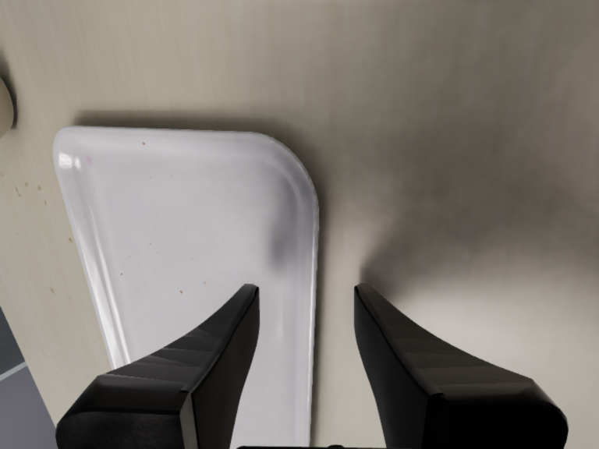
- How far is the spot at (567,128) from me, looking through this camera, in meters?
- Estimated at 0.079 m.
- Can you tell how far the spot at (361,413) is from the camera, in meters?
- Its depth is about 0.148 m.
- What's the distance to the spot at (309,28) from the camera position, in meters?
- The spot at (309,28) sits about 0.102 m away.
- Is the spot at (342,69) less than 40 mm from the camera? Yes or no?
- No
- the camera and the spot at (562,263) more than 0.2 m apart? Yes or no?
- No
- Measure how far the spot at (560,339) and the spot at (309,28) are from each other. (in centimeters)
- Just about 14.0 cm.
